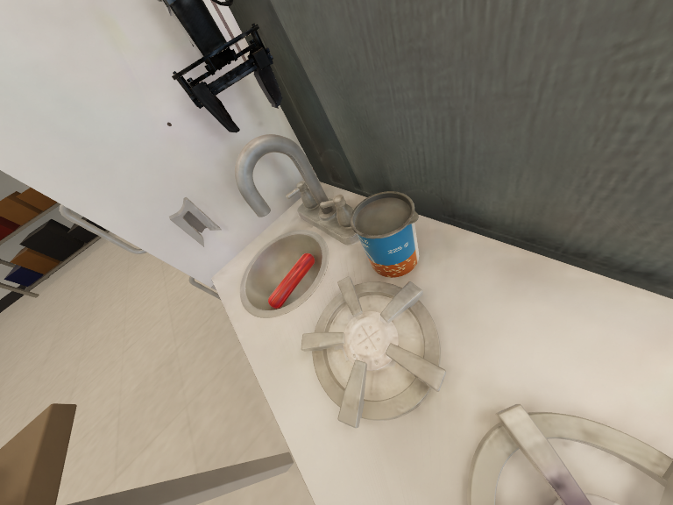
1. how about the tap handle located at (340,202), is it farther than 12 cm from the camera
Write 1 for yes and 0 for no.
1
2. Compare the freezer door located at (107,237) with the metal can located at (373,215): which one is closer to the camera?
the metal can
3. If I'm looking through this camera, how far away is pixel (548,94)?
about 15.7 cm
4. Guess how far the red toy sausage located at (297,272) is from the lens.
about 33.7 cm
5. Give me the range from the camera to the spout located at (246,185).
about 23.8 cm
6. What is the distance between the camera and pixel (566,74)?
about 14.4 cm
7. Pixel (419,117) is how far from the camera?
about 24.1 cm
